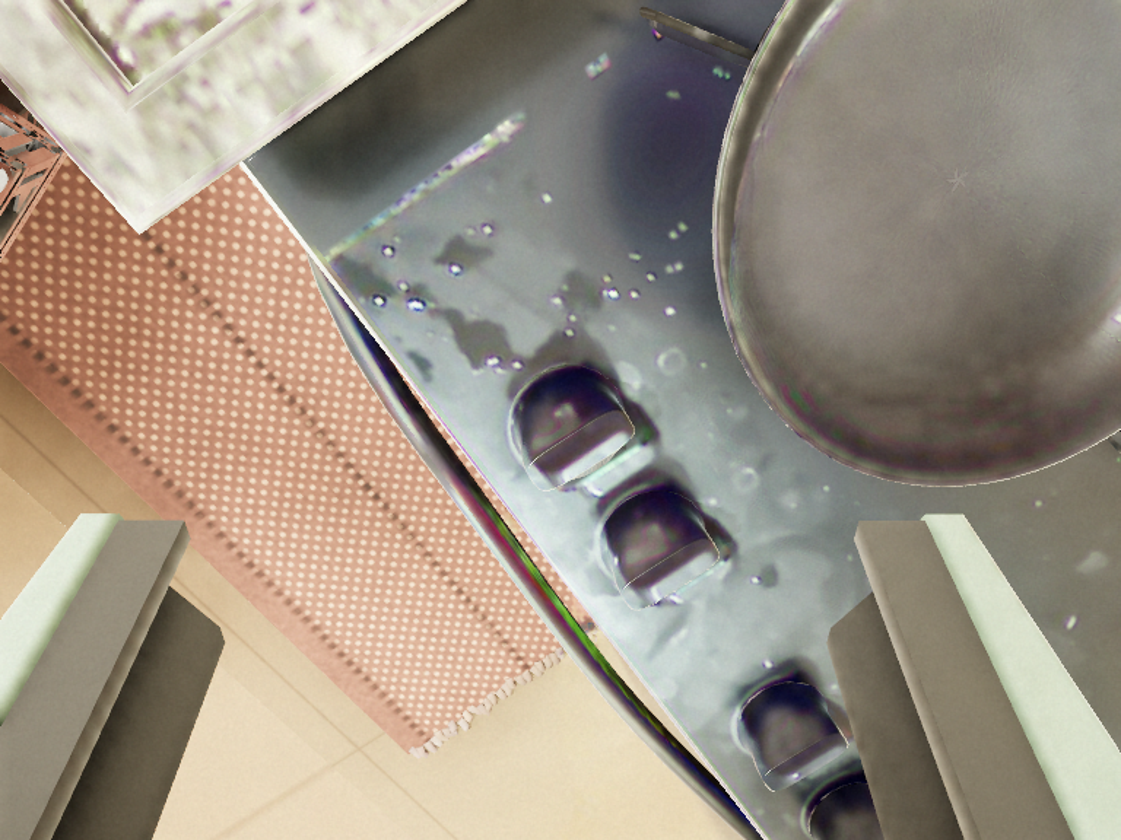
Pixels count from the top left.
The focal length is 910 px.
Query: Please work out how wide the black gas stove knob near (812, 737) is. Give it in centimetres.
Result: 4.2 centimetres
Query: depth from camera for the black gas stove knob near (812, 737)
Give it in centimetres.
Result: 39.5 centimetres
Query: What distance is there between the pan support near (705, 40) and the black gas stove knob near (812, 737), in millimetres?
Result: 289 millimetres
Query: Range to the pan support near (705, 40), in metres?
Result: 0.259 metres
